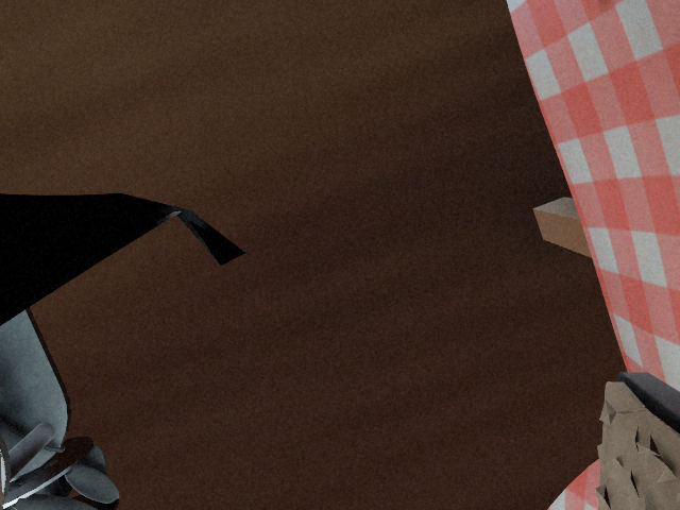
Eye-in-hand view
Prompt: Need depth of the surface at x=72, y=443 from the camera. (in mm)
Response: 834

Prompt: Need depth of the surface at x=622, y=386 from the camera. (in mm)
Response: 90

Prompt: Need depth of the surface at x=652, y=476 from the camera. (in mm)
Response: 77

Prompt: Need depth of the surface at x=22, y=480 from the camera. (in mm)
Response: 758

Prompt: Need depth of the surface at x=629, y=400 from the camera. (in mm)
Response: 85

